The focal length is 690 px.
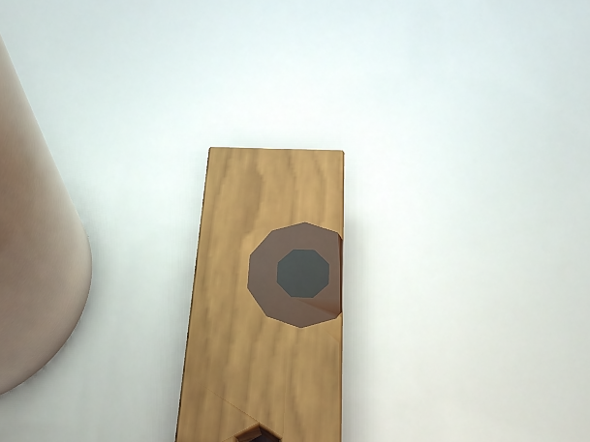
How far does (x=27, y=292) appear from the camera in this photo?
0.11 meters

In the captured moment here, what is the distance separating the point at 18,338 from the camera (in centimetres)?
11.5

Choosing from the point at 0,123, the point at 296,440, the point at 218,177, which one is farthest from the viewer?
the point at 218,177

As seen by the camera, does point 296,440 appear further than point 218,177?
No

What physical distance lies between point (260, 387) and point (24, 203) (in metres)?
0.05

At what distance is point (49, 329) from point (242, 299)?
0.04 metres

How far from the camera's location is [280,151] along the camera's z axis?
0.13 metres

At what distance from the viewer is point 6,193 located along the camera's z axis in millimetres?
91

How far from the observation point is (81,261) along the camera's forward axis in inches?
5.15

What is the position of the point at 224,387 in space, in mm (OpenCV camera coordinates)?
(-11, 27, 110)

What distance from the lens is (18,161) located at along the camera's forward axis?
3.67 inches

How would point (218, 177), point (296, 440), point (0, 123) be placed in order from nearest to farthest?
point (0, 123)
point (296, 440)
point (218, 177)

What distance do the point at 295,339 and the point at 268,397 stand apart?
0.41 inches

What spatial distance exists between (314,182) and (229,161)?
0.055ft

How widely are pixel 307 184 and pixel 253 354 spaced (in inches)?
1.32

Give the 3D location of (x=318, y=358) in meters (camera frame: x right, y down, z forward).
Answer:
(0.004, 0.022, 0.112)

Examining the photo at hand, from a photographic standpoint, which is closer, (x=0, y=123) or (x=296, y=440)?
(x=0, y=123)

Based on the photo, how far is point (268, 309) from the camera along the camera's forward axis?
0.381 ft

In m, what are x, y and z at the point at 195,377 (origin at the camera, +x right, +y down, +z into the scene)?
(-0.016, 0.025, 0.111)

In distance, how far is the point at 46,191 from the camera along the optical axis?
0.347 ft

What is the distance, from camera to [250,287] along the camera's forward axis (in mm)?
118
